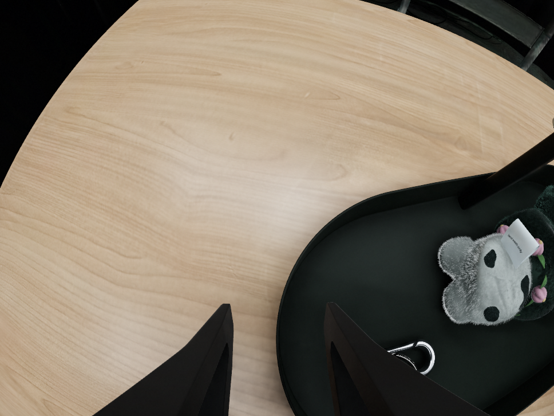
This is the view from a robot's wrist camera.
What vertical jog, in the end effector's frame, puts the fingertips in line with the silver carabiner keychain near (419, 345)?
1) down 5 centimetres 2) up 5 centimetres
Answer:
1
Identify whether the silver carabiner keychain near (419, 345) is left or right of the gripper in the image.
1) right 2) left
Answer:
1
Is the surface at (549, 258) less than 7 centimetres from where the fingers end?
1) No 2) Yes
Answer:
1
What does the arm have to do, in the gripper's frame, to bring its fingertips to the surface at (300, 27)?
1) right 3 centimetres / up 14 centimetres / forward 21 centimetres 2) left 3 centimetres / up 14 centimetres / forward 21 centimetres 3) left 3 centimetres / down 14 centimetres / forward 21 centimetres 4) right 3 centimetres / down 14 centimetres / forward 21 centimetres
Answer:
1
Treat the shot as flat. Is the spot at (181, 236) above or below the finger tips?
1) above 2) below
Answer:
1
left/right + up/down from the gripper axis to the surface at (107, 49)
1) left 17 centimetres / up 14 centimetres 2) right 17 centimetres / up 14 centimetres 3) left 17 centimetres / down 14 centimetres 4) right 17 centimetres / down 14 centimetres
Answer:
1
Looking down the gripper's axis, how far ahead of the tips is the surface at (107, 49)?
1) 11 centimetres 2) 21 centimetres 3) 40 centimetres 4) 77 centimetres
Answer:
2
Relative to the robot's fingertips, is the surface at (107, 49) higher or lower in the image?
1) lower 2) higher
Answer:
2
